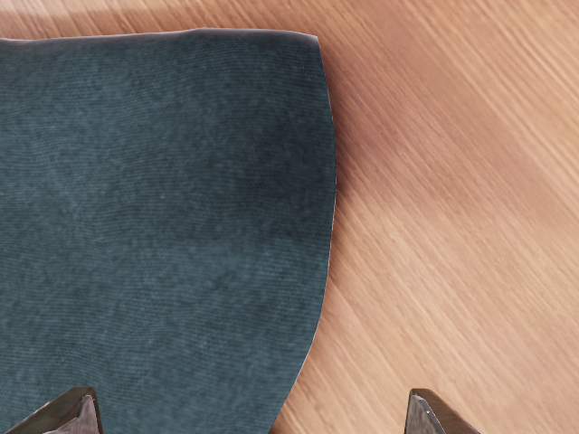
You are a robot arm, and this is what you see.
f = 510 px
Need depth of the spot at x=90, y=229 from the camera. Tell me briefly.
Approximately 14.7 cm.

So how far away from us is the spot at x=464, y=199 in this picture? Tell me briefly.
Approximately 15.2 cm.

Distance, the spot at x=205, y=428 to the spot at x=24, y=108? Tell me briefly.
Roughly 10.4 cm in a straight line.

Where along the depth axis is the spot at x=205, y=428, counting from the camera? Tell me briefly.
Its depth is about 13.7 cm.

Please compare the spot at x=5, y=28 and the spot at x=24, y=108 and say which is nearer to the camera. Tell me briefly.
The spot at x=24, y=108, I think.

